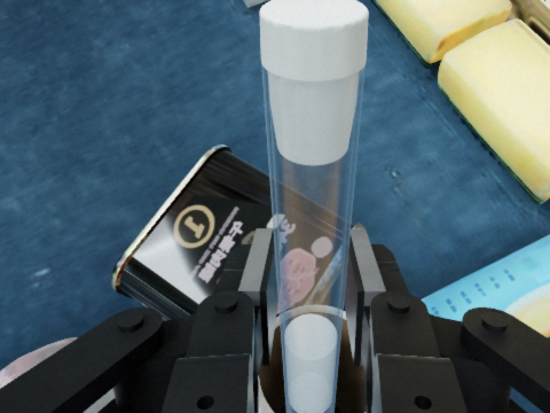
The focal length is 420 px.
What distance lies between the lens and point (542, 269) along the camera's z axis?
0.20 m

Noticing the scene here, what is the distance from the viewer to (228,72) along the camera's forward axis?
0.31 m

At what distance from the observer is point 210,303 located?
0.09 m

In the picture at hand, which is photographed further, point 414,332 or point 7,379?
point 7,379

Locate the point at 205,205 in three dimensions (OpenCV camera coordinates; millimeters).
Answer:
(-35, 0, 220)

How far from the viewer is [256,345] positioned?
0.309ft

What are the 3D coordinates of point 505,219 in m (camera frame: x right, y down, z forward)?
(0.146, 0.008, 0.256)

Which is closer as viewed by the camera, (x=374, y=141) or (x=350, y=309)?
(x=350, y=309)

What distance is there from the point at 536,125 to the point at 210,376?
0.823ft

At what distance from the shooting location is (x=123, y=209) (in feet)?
0.91

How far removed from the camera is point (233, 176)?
225 millimetres

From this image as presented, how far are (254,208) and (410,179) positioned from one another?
114 mm

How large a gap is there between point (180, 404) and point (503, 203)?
256 mm

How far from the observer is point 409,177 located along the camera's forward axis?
0.890 feet

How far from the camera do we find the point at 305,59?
0.07m

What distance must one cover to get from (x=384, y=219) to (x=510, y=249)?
0.258ft

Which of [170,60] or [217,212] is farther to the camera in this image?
[170,60]
